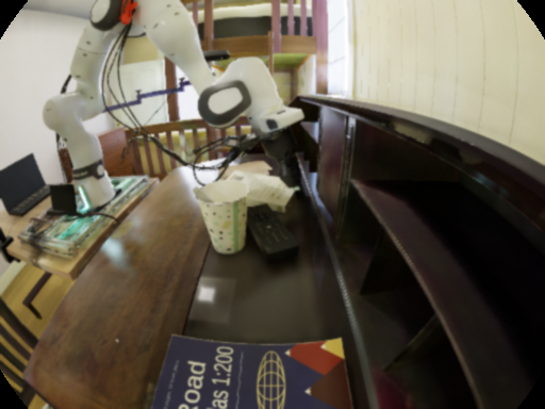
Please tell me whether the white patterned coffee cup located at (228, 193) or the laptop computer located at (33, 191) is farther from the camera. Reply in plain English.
The laptop computer is deeper.
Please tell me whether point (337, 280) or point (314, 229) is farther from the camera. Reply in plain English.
Point (314, 229) is deeper.
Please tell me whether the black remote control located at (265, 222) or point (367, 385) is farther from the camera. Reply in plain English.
The black remote control located at (265, 222) is deeper.
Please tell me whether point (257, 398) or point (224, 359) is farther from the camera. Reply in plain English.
Point (224, 359) is deeper.
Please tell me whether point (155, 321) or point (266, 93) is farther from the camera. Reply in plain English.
Point (266, 93) is deeper.
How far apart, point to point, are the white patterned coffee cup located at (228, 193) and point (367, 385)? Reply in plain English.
Looks like 36.6 cm.
